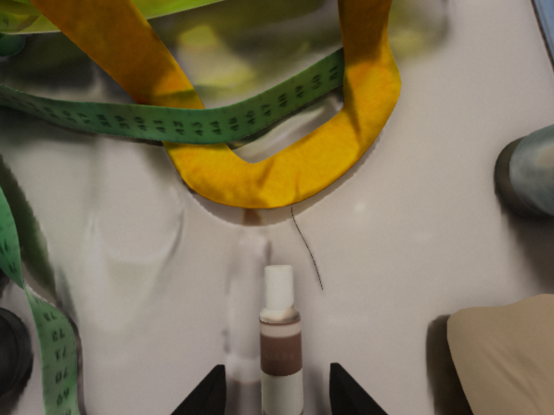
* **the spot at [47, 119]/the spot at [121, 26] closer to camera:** spot at [121, 26]
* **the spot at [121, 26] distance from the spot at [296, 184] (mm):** 105
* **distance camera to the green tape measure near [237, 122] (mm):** 136
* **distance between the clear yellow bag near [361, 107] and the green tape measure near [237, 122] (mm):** 68
